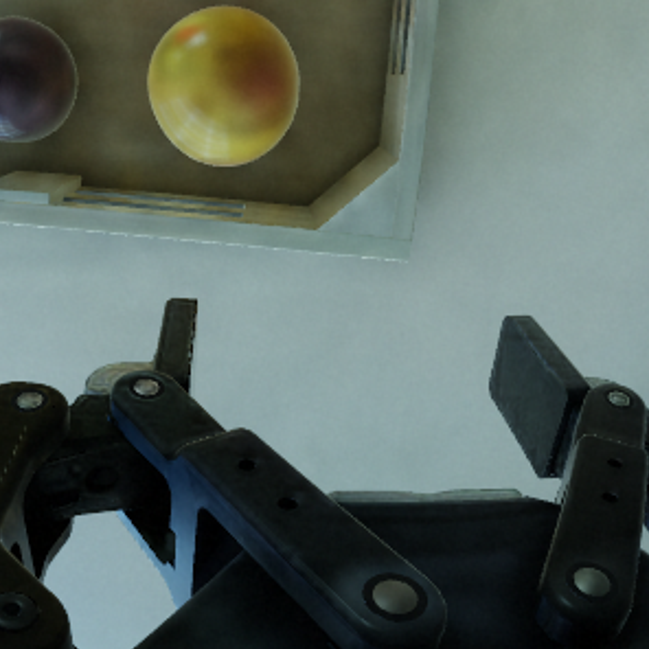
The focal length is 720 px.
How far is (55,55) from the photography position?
0.802ft

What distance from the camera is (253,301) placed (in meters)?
0.327

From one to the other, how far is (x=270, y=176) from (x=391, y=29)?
0.268 ft

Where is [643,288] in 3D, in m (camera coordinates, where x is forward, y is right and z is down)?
(0.342, 0.161, -0.015)

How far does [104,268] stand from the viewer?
0.316 m

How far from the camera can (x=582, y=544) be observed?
8.5cm

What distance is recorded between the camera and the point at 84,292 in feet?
1.047

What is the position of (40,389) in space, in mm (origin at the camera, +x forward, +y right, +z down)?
(108, -45, 11)

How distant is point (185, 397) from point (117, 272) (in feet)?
0.720

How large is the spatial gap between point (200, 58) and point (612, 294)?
22.9 centimetres

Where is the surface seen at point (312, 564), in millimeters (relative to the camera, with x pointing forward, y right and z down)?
(78, -1, 27)

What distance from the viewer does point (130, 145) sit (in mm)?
294

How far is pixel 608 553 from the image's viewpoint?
0.273ft

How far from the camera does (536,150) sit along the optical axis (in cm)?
31.4

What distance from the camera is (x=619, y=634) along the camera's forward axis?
7.9cm
